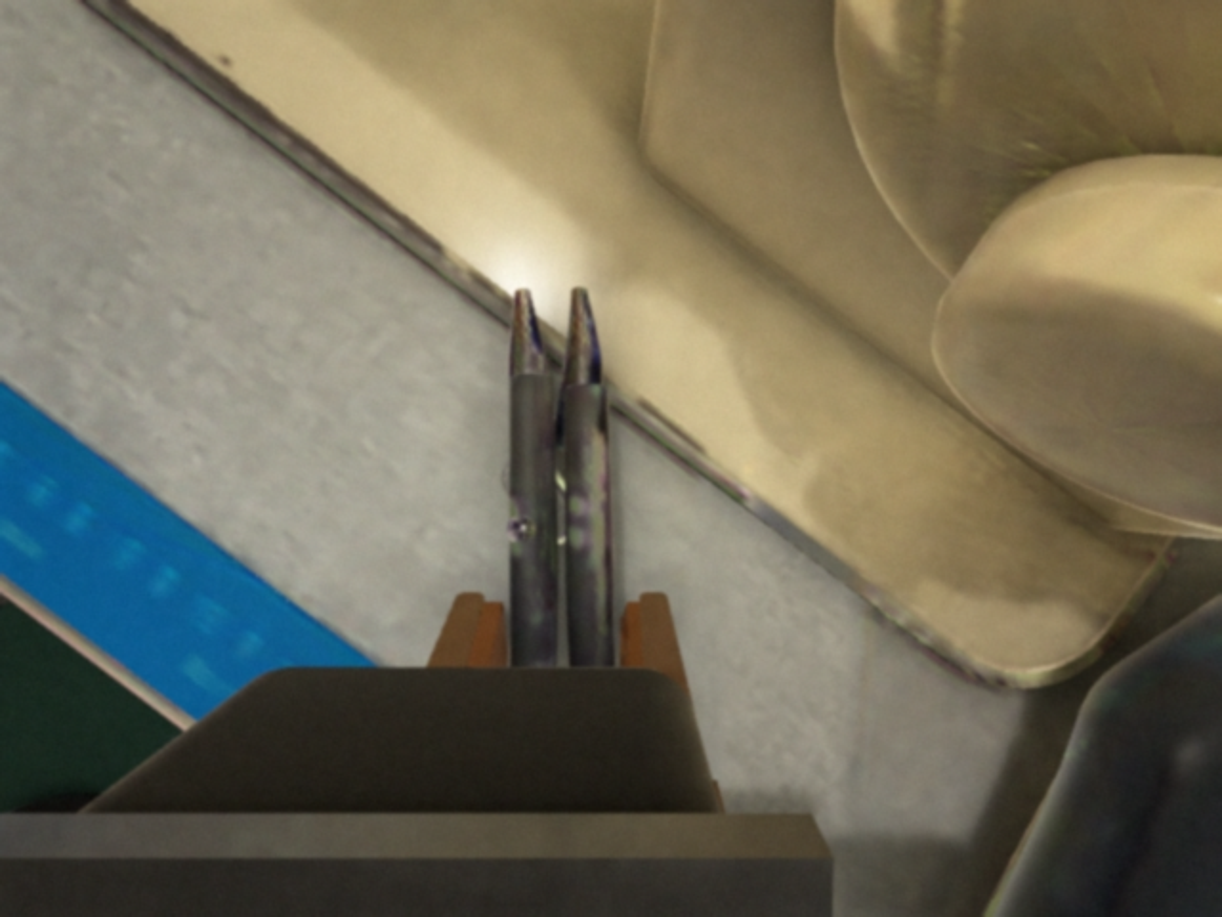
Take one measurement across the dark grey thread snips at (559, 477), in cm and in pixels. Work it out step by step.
Real span ≈ 1.6 cm
Edge pixels: (510, 479), (610, 476)
Apparent span = √((610 - 510)² + (479 - 476)²) = 100 px
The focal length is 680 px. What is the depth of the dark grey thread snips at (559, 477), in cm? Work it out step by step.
Distance = focal length · real span / apparent span = 680 · 1.6 / 100 = 10.9 cm
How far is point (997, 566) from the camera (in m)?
0.135
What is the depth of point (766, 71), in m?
0.087
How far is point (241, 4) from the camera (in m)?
0.133
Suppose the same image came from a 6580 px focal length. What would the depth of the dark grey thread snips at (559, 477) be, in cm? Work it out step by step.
Distance = focal length · real span / apparent span = 6580 · 1.6 / 100 = 105.3 cm
